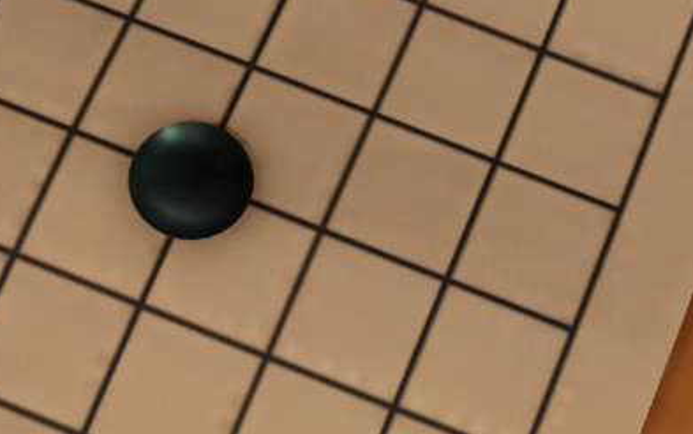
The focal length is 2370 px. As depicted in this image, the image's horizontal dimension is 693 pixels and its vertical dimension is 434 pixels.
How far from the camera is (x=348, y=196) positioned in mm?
400

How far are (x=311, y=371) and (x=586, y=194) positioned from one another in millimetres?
57

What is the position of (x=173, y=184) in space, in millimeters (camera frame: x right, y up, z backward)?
(-29, 5, -393)

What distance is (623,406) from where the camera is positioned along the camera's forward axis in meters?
0.39

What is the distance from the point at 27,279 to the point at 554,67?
9.8 cm

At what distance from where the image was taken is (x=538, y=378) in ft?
1.28

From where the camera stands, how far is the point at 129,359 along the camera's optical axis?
390 mm

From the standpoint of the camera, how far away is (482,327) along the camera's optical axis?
1.291 feet

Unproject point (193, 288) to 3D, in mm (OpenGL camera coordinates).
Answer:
(-25, -12, -394)

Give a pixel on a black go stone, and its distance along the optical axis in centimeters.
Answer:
(187, 194), 39.2 centimeters

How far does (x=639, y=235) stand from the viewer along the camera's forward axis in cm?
40.1

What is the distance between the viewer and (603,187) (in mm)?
405

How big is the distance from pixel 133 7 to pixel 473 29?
59 millimetres

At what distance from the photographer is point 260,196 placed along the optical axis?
399mm

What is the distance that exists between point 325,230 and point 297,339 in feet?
0.06
